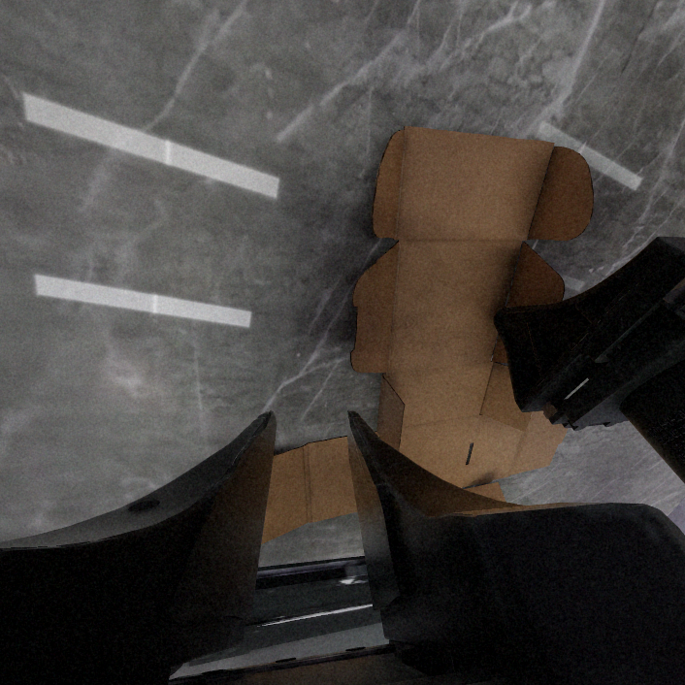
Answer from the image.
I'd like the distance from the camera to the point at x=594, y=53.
178 mm
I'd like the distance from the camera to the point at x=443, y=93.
168 mm
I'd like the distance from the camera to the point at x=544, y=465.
339 mm
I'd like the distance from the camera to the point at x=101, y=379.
186 mm
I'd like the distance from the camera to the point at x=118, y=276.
167 mm
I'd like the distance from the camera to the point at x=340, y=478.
267 mm
